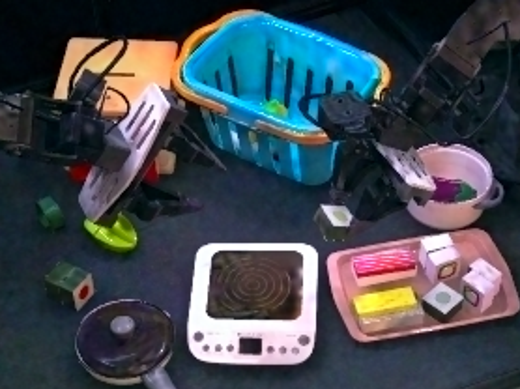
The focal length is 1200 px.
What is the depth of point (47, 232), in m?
1.575
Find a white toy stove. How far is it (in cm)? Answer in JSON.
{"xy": [262, 296], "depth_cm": 146.2}
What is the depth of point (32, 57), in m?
1.707
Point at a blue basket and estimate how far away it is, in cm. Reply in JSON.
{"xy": [343, 60], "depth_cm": 162.3}
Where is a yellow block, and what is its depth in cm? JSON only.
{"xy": [375, 309], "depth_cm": 144.8}
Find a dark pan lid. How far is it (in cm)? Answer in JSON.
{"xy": [130, 339], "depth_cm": 140.3}
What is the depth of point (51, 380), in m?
1.423
